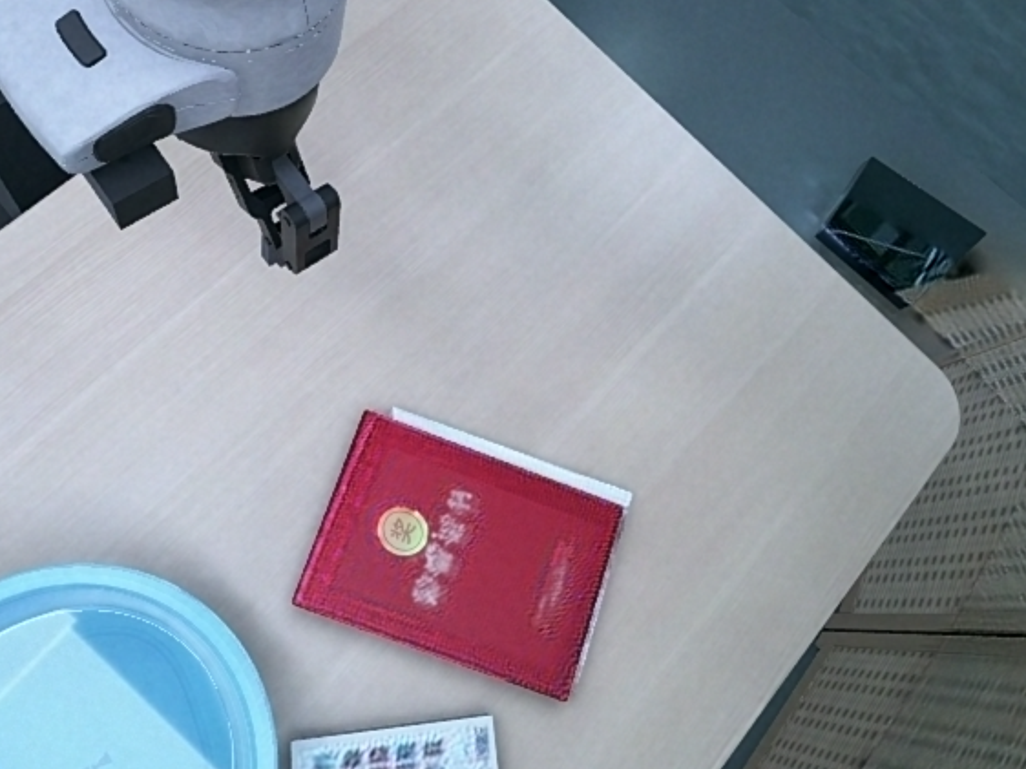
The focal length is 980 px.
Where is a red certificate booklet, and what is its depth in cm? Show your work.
Pixel: (408, 512)
Edges: (328, 500), (602, 598)
Size in the image = √((602 − 328)² + (598 − 500)²) = 291 px
Physical size ≈ 22.7 cm
Distance = focal length × physical size ÷ size in the image = 980 × 22.7 ÷ 291 = 76.4 cm
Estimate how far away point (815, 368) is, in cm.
87.8
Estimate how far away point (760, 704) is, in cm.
77.4
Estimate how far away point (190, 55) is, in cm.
33.1
